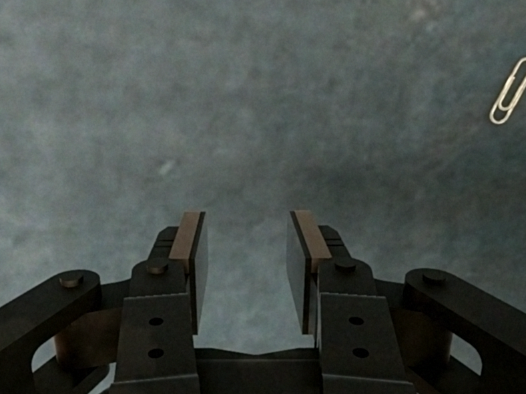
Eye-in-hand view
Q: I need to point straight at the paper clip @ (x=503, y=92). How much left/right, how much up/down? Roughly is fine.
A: 4 inches to the right, then 2 inches up
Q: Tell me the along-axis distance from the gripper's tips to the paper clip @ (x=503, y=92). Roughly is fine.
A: 3 inches
